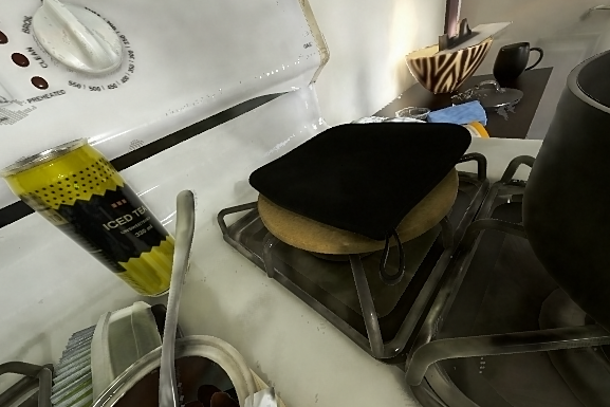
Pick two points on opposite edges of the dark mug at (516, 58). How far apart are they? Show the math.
Real size ≈ 12.7 cm
Edge pixels: (513, 43), (521, 74)
Size in the image = √((521 - 513)² + (74 - 43)²) = 32 px
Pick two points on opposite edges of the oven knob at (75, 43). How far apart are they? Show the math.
Real size ≈ 5.3 cm
Edge pixels: (67, 67), (87, 9)
Size in the image = √((87 - 67)² + (67 - 9)²) = 61 px
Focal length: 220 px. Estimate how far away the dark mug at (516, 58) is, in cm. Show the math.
Distance from the camera = focal length × real size / size in the image = 220 × 12.7 / 32 = 87.3 cm
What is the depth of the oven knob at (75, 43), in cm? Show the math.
Distance from the camera = focal length × real size / size in the image = 220 × 5.3 / 61 = 19.1 cm
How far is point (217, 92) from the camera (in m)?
0.26
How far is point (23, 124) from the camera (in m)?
0.18
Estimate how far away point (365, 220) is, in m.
0.15
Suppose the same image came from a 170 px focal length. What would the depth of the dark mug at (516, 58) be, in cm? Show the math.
Distance from the camera = focal length × real size / size in the image = 170 × 12.7 / 32 = 67.5 cm
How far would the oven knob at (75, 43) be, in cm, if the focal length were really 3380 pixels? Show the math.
Distance from the camera = focal length × real size / size in the image = 3380 × 5.3 / 61 = 293.7 cm
